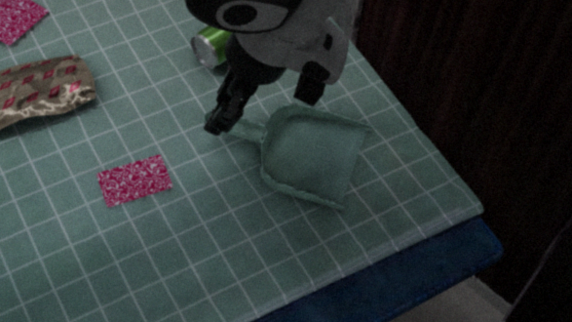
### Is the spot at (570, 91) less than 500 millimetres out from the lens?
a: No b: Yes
a: No

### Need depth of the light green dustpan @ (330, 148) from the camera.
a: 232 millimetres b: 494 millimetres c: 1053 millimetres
c: 1053 millimetres

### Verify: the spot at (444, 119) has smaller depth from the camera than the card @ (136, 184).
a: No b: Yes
a: No

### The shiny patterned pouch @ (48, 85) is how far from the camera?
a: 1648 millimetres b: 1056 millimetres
b: 1056 millimetres

